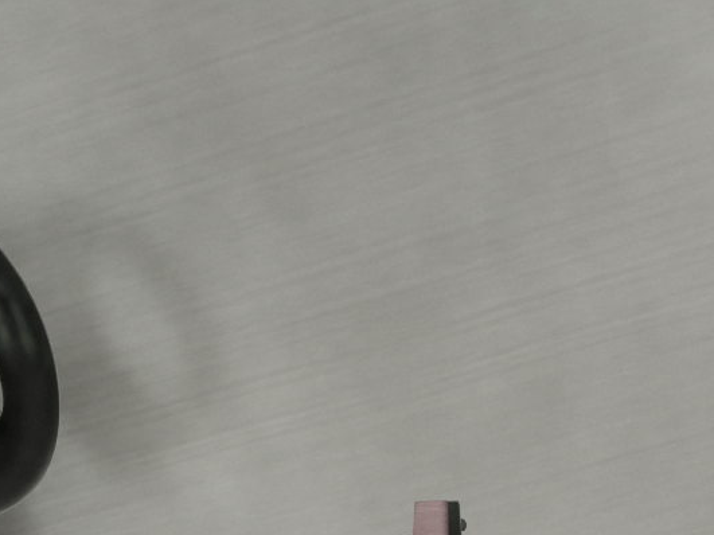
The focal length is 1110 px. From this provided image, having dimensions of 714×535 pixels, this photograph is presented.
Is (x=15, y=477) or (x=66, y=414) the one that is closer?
(x=15, y=477)

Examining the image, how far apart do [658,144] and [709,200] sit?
0.070 feet

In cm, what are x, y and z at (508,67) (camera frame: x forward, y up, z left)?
(29.5, 5.3, -4.0)

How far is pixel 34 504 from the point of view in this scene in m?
0.34

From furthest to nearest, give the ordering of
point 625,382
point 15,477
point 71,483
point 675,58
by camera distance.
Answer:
1. point 71,483
2. point 625,382
3. point 675,58
4. point 15,477

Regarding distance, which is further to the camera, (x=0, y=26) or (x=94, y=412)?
(x=94, y=412)

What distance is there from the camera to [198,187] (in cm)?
31.0

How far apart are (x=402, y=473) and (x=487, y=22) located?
0.13 m

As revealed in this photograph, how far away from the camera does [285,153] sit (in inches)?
12.04

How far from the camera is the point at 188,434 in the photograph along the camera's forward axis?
330 mm

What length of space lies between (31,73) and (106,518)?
5.24 inches

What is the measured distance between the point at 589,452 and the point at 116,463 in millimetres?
141

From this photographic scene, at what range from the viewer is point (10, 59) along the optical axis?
0.30m

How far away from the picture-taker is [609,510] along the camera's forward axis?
0.33 m

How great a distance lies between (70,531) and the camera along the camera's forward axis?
0.34 m

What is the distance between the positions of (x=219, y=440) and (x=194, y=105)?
0.10 meters

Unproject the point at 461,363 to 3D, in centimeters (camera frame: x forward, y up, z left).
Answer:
(31.8, -2.8, -3.0)

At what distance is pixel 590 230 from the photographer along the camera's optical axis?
0.30 metres

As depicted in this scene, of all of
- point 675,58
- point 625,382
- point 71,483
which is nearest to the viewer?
point 675,58

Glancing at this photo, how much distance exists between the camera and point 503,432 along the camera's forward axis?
0.32 meters

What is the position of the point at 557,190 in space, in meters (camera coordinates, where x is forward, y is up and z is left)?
(0.303, 0.021, -0.055)

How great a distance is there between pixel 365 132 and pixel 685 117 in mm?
86

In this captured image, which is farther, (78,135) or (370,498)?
(370,498)
